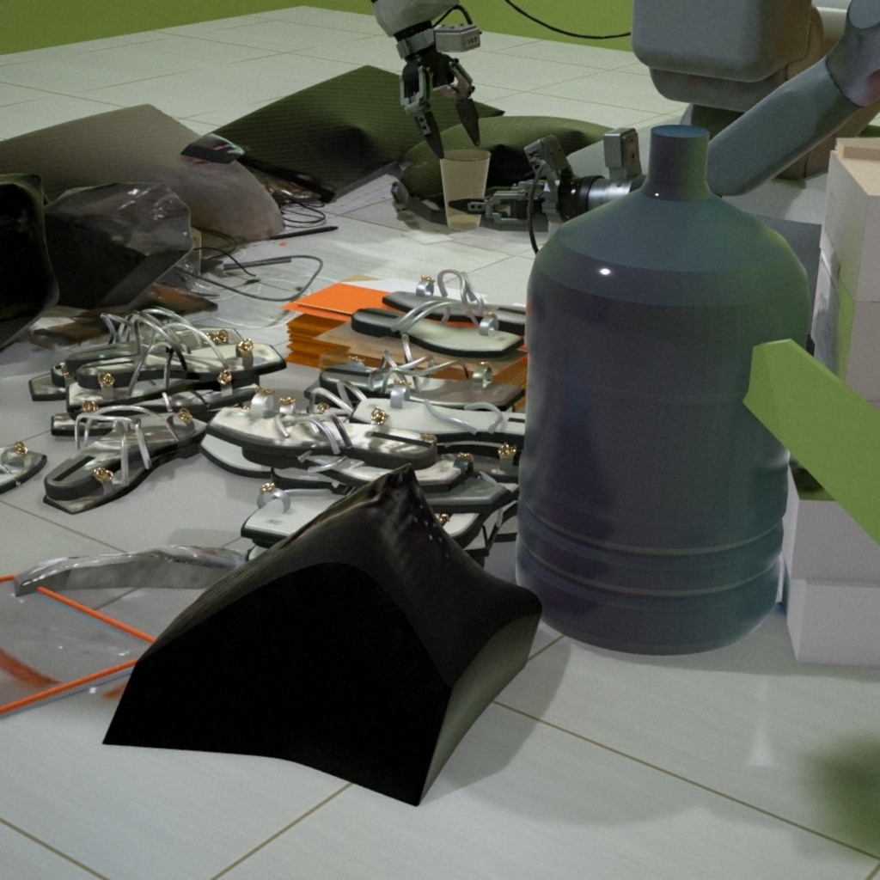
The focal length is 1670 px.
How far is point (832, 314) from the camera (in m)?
1.603
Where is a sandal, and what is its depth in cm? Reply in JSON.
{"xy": [406, 445], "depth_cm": 177.6}
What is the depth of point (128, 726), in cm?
146.9
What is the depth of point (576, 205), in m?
2.001
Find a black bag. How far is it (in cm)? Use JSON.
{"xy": [368, 658], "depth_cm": 146.2}
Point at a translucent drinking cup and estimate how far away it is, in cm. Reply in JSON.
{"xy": [457, 176], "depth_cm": 208.2}
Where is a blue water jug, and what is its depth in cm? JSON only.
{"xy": [662, 507], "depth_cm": 154.7}
